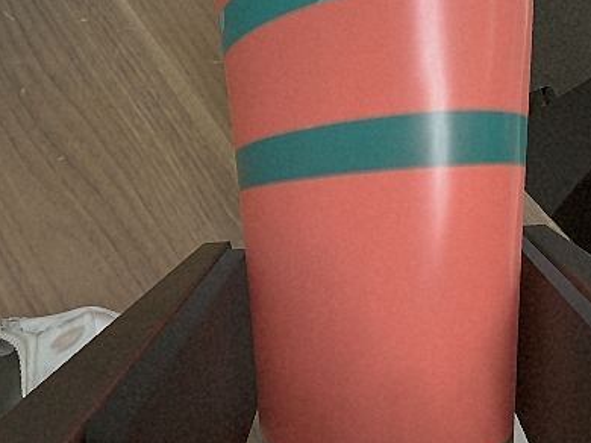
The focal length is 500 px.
How far does the spot at pixel (396, 88) lie from the point of view of this shot?

51 millimeters

Tell me which of the spot at pixel (529, 404) and the spot at pixel (156, 152) sits nearer to the lens.

the spot at pixel (529, 404)

Estimate how far the spot at pixel (75, 78) lies from the spot at pixel (396, 88) in the physical scene.

300 millimeters

Compute the norm of the vector from the spot at pixel (185, 304) to the spot at pixel (235, 378).

13 millimeters

Tell me how far into the scene the spot at pixel (155, 258) sits, measured from the camera.

259 millimeters

please estimate depth for the spot at pixel (185, 304)

57 millimeters

Looking at this photo, what's the depth of the spot at pixel (235, 378)?

63 millimeters

